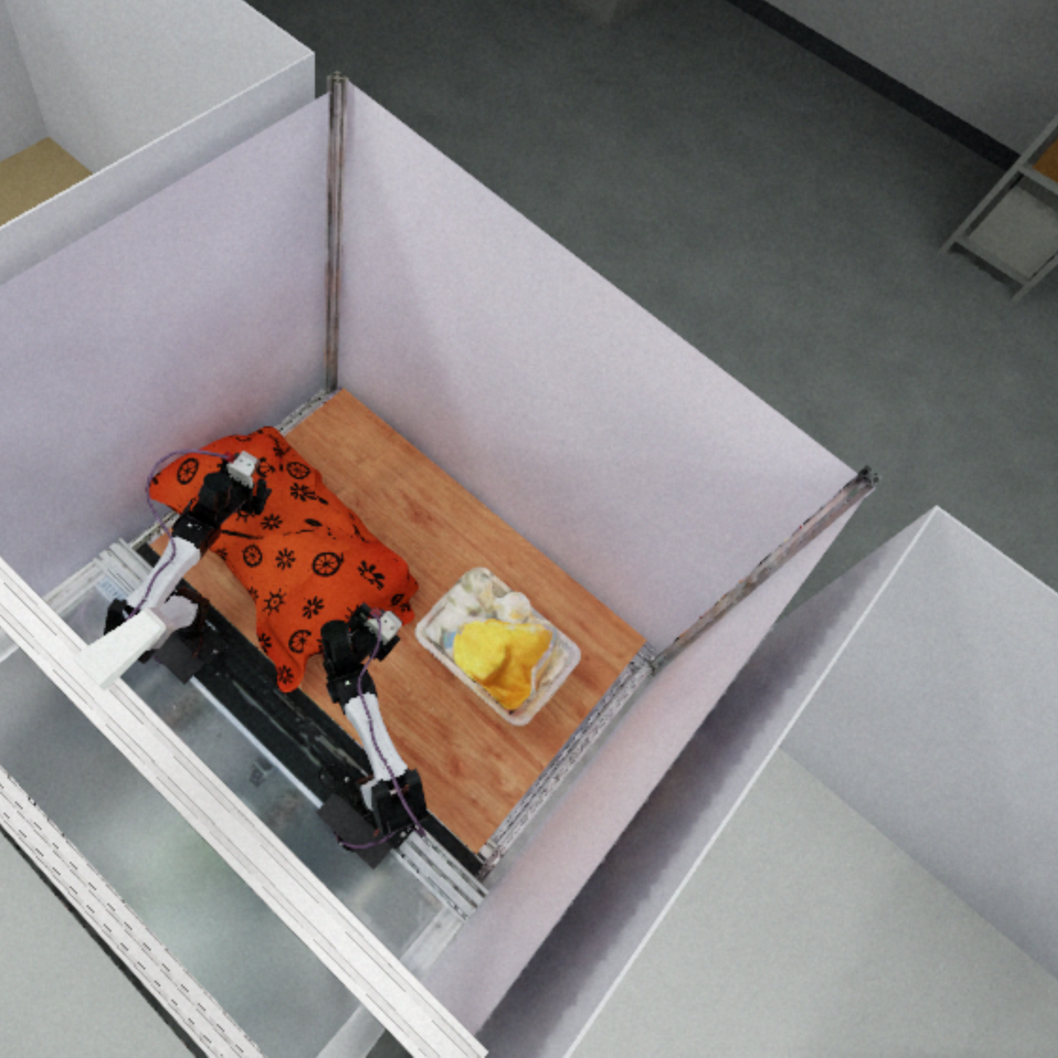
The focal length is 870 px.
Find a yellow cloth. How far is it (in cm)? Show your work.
Position in the image: (504, 661)
Edges: (454, 640), (531, 670)
Size in pixels = √((531 - 454)² + (670 - 640)²) = 83 px
True size ≈ 19.6 cm
Depth = focal length × true size / size in pixels = 870 × 19.6 / 83 = 205.4 cm
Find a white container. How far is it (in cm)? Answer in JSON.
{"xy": [421, 636], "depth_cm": 206.8}
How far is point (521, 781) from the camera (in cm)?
204.6
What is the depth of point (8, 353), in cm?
148.5
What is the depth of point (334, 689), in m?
1.695
